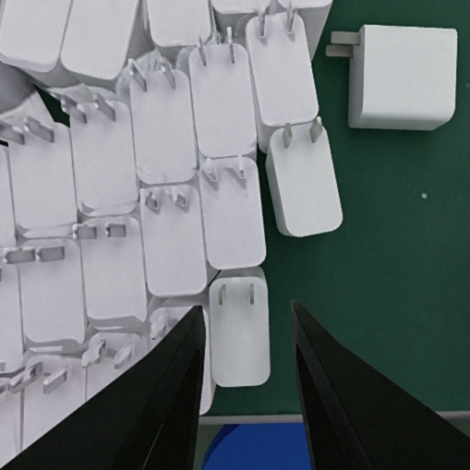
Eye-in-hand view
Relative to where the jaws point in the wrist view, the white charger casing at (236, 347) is three centimetres down.
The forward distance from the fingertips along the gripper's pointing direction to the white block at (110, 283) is three centimetres.
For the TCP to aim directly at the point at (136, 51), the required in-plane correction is five centimetres left and nine centimetres up.
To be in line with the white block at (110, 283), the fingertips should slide six centimetres left.
